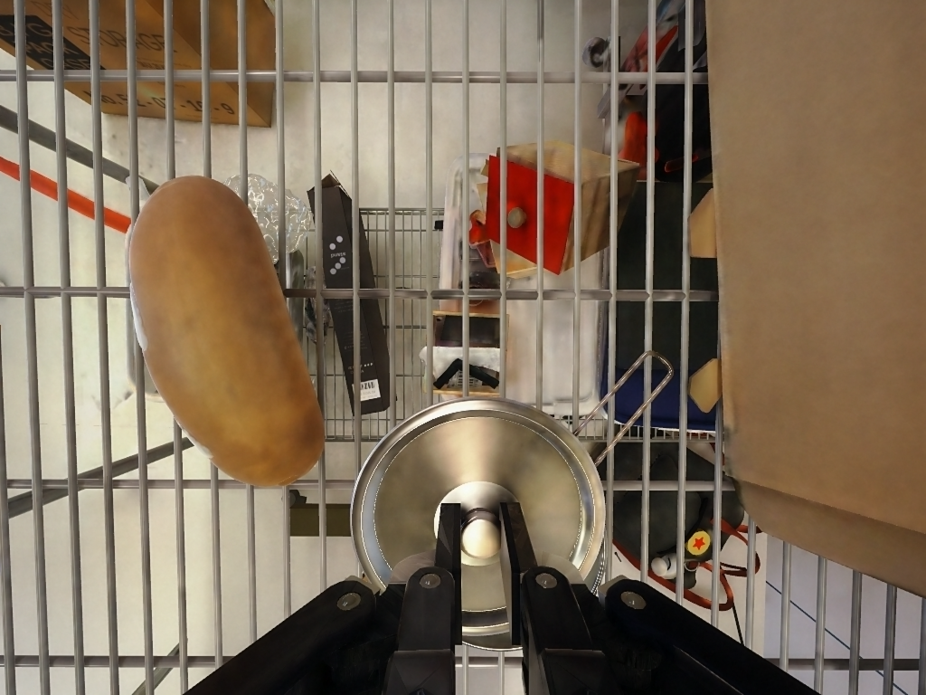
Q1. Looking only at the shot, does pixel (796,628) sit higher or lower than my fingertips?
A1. lower

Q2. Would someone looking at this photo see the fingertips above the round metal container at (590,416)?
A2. no

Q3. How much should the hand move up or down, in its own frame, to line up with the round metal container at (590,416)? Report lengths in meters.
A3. up: 0.035

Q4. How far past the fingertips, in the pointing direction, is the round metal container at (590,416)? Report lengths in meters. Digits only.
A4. 0.031

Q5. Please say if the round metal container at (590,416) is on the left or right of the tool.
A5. right

